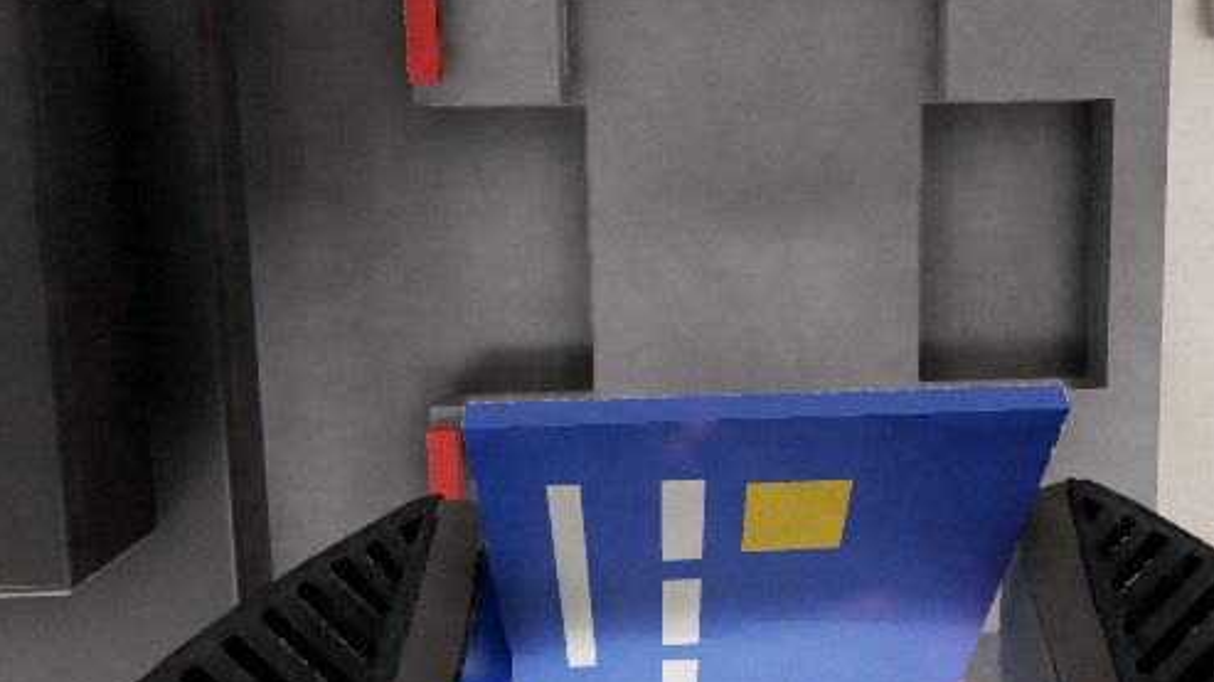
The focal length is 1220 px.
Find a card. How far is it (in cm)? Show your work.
Location: (796, 535)
Edges: (497, 604), (999, 587)
Size in pixels = √((999 - 497)² + (604 - 587)²) = 502 px
Actual size ≈ 5.4 cm
Distance = focal length · actual size / size in pixels = 1220 · 5.4 / 502 = 13.1 cm
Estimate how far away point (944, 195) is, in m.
0.200
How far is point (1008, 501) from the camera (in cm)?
12.1
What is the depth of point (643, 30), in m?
0.186
